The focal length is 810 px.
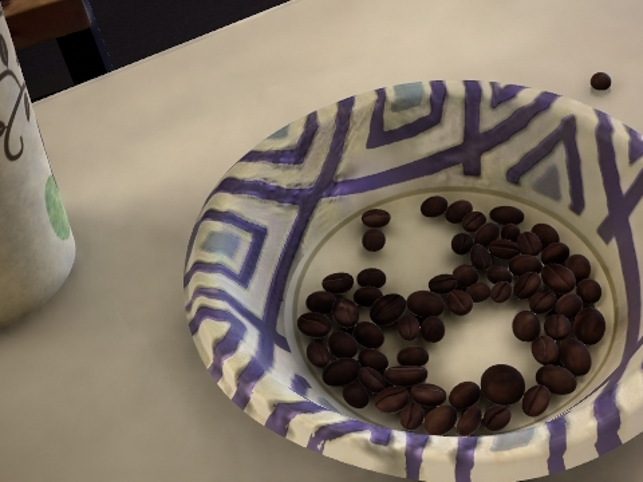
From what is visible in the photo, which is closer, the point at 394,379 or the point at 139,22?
the point at 394,379

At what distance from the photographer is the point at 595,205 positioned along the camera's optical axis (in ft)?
0.841

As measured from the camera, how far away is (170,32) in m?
2.065

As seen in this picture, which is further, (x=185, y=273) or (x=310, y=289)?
(x=310, y=289)

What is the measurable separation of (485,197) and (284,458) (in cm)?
11.6

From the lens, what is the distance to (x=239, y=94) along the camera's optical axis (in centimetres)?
35.0

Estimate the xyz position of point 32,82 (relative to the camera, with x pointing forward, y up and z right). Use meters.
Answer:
(1.760, 0.341, -0.620)

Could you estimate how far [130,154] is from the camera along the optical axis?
0.330 m

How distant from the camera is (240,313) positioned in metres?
0.228

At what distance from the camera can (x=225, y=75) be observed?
0.361m

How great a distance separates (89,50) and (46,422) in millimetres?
529

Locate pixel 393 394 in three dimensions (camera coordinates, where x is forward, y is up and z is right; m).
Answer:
(0.228, -0.043, 0.020)

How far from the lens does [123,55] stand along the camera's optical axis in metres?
2.016

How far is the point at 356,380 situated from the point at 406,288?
3.8 centimetres

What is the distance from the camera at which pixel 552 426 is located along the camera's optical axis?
184 millimetres

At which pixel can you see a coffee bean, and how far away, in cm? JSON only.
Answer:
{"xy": [338, 375], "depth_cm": 23.4}

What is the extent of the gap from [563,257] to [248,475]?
118 millimetres

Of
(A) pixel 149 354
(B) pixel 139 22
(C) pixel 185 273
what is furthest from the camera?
(B) pixel 139 22
